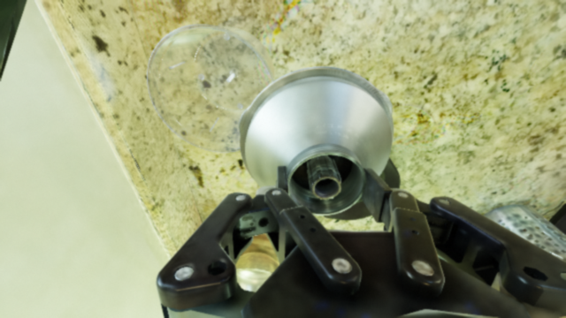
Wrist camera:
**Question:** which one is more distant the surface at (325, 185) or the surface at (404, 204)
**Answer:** the surface at (325, 185)

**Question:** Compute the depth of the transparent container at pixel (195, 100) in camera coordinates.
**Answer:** 31.9 cm

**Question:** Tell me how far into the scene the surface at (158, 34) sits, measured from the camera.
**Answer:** 30.3 cm

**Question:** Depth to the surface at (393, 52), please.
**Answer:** 30.6 cm

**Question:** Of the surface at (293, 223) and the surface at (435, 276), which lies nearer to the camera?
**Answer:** the surface at (435, 276)

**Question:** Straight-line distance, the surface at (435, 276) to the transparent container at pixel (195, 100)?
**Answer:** 32.5 cm

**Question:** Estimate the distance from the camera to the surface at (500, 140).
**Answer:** 37.5 cm

